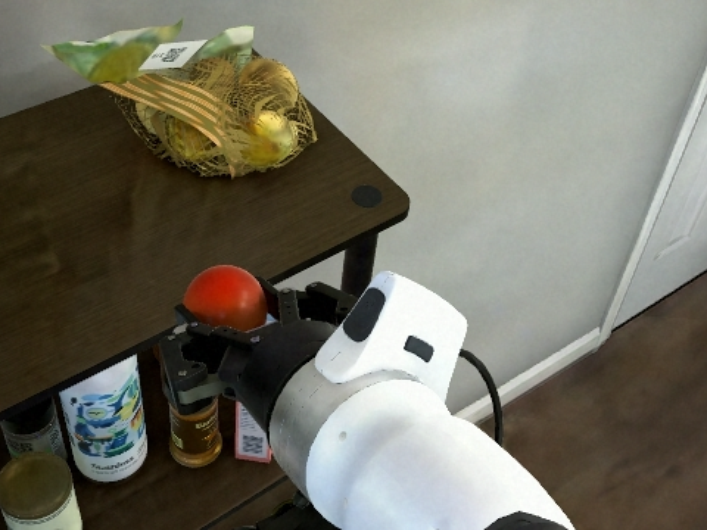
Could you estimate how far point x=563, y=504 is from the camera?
2.34 m
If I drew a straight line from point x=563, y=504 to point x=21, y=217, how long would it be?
1.79 m
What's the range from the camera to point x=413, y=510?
0.44 m
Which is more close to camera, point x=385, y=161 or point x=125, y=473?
point x=125, y=473
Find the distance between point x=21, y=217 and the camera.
0.84 m
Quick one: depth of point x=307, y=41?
1.27 m
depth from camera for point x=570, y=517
2.32 m
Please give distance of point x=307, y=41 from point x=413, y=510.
0.92 m
